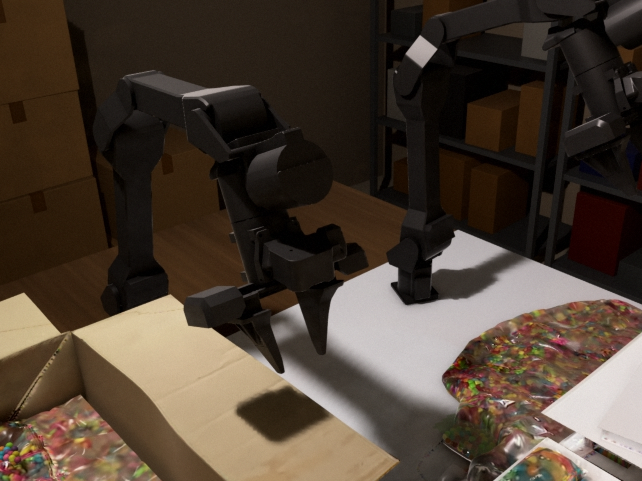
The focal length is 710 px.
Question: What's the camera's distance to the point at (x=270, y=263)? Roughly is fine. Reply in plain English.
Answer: The point at (x=270, y=263) lies at roughly 26 inches from the camera.

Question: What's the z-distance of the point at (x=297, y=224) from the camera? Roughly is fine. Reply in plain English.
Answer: The point at (x=297, y=224) lies at roughly 27 inches from the camera.

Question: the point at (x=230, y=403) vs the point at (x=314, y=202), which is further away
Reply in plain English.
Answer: Of the point at (x=230, y=403) and the point at (x=314, y=202), the more remote from the camera is the point at (x=230, y=403).

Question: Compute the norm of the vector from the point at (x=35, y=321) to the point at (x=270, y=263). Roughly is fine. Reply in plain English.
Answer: As the crow flies, the point at (x=35, y=321) to the point at (x=270, y=263) is 15 inches.

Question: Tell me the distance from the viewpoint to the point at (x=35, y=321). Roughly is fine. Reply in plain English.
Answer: The range from the camera to the point at (x=35, y=321) is 35 inches.

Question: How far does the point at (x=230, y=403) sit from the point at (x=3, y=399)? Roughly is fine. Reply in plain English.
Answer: From the point at (x=3, y=399) to the point at (x=230, y=403) it is 12 inches.

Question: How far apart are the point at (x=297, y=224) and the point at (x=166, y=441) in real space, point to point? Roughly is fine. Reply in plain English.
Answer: A string stretched from the point at (x=297, y=224) to the point at (x=166, y=441) would measure 11 inches.

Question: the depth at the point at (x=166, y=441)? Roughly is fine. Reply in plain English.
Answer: Measured from the camera, the point at (x=166, y=441) is 29 inches away.

